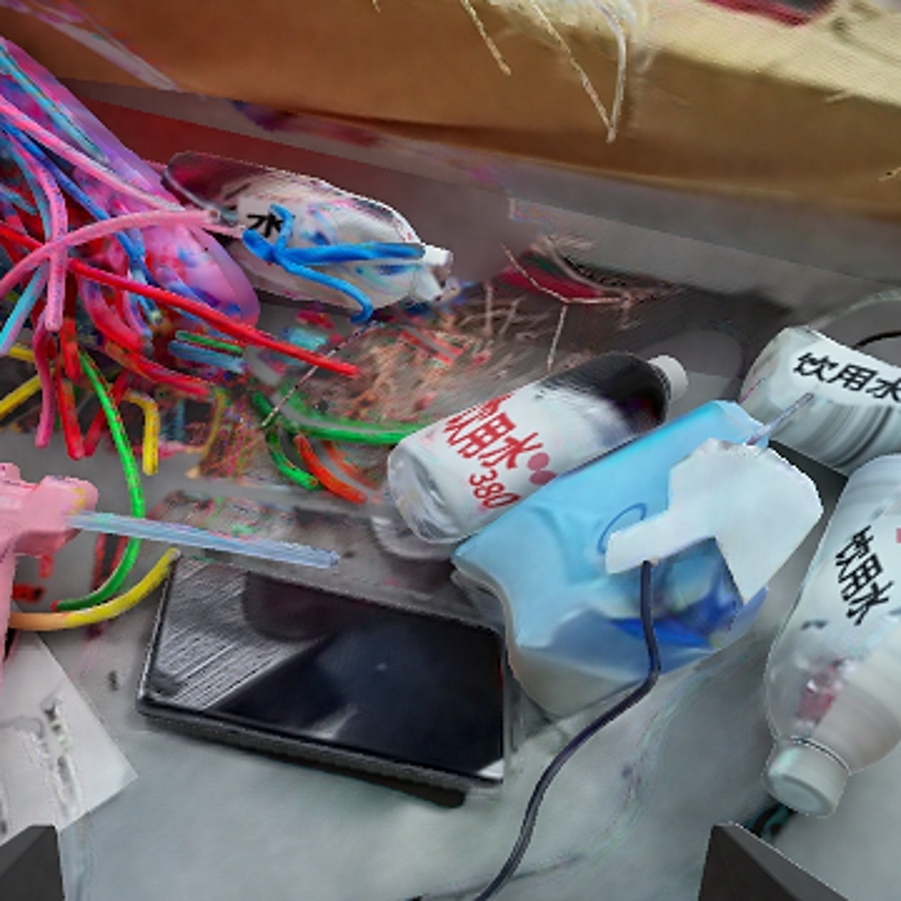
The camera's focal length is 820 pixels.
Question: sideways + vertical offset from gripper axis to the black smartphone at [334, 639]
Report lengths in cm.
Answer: left: 2.3 and down: 11.0

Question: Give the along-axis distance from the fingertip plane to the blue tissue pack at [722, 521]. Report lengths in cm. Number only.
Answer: 24.0

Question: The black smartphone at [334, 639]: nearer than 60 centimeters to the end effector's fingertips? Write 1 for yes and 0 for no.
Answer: 1

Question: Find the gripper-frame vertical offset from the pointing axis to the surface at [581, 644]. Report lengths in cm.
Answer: down: 10.2

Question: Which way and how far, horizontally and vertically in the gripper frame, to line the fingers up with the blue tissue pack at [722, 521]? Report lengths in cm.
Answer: right: 14.4 and down: 5.7

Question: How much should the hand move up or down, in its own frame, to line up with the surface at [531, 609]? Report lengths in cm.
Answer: down: 8.6

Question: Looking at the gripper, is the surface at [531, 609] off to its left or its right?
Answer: right

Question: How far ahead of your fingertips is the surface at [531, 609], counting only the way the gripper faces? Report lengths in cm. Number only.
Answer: 21.7

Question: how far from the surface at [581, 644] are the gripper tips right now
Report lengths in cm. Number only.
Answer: 25.3

